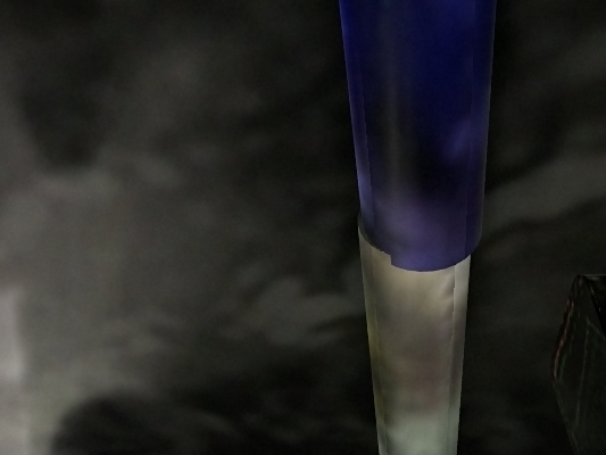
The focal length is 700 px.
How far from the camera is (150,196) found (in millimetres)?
115

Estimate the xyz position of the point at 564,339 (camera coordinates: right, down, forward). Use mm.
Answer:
(38, 16, 101)

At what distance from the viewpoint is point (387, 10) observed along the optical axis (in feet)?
0.232

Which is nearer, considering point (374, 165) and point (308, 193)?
point (374, 165)

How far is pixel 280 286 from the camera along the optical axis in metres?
0.129

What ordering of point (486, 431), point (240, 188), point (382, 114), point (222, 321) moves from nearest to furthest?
point (382, 114) → point (240, 188) → point (222, 321) → point (486, 431)

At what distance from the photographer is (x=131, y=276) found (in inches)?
5.09

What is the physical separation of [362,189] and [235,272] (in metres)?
0.041

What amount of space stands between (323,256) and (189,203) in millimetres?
25

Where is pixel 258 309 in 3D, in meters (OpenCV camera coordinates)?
(-0.009, 0.016, 0.134)

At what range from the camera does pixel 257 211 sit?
0.380 ft

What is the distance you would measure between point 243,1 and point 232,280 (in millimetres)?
55

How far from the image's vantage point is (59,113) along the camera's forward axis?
10.4 cm

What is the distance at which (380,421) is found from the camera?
13.6cm

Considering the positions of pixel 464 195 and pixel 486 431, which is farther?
pixel 486 431

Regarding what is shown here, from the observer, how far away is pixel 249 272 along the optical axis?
12.7 cm

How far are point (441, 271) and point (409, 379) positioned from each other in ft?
0.089
